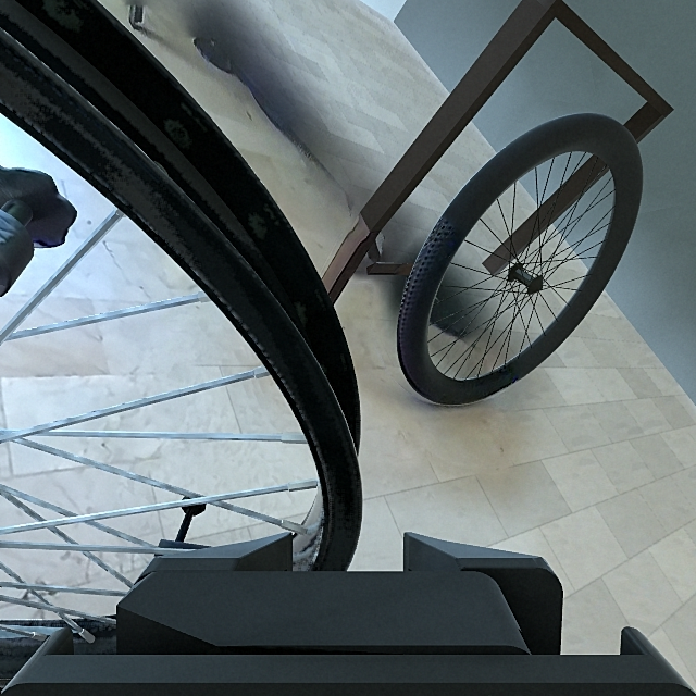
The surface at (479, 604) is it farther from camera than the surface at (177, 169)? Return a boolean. False
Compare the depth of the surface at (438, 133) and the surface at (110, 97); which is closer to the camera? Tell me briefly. I'd say the surface at (110, 97).
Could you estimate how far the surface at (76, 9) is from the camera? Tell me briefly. 111 mm.
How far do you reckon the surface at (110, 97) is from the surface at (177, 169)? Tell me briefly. It's about 20 mm.
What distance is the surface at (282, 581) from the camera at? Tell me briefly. Close to 101 mm.
